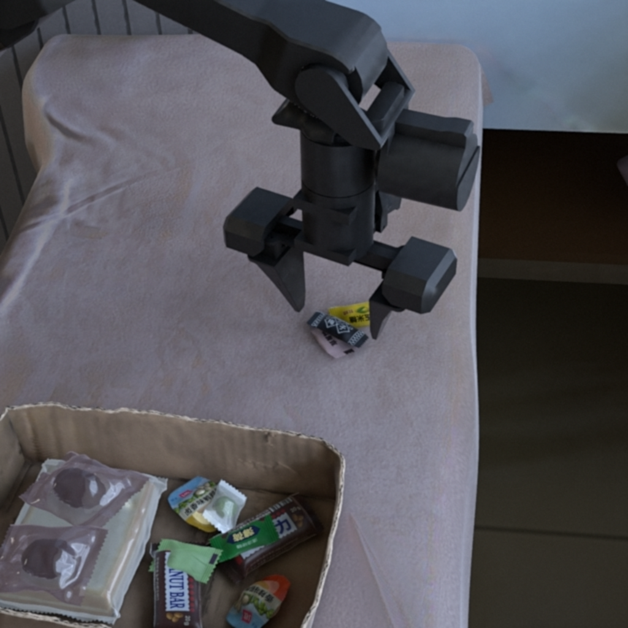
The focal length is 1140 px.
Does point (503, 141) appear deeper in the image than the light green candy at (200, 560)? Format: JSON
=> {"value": true}
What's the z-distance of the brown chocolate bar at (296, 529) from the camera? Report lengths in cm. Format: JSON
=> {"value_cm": 81.4}
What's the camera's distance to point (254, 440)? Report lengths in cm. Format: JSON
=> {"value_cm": 83.8}
